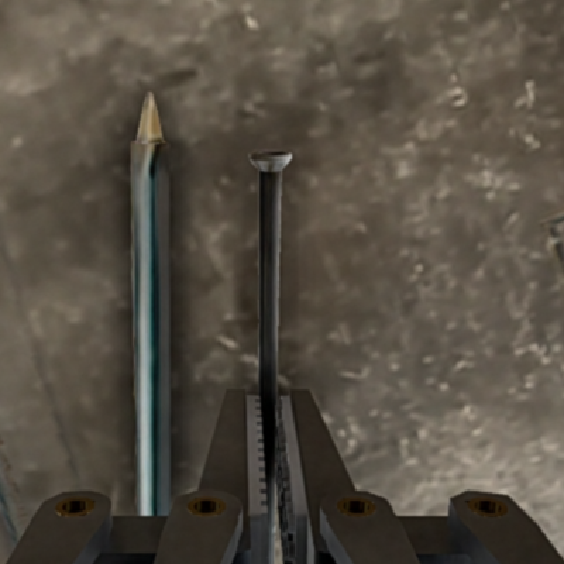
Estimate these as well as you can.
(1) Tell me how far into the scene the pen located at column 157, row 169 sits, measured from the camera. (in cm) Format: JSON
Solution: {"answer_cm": 19.3}
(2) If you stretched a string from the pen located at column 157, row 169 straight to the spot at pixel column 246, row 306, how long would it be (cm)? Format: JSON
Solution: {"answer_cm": 4.1}
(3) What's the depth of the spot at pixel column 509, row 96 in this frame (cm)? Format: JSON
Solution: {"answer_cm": 20.2}
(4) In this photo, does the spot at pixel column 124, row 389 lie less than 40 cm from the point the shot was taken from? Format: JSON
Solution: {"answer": true}
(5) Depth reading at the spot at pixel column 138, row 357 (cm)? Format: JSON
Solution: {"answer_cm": 20.4}
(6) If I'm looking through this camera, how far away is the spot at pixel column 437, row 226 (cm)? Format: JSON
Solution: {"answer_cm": 20.8}
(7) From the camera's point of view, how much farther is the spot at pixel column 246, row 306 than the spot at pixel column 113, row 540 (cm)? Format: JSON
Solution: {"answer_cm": 8.0}
